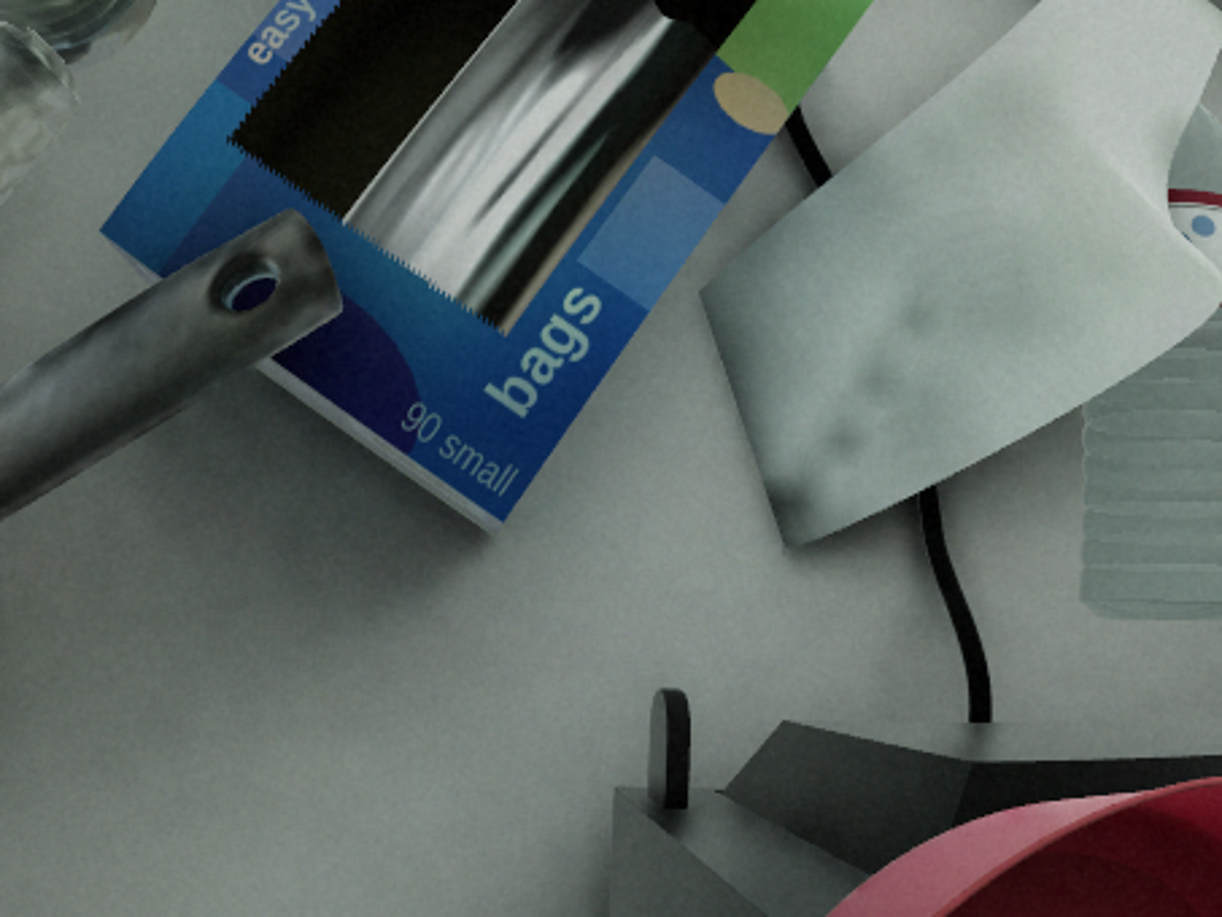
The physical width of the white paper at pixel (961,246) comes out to 4.1 in.
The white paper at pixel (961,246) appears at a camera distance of 14.5 in.
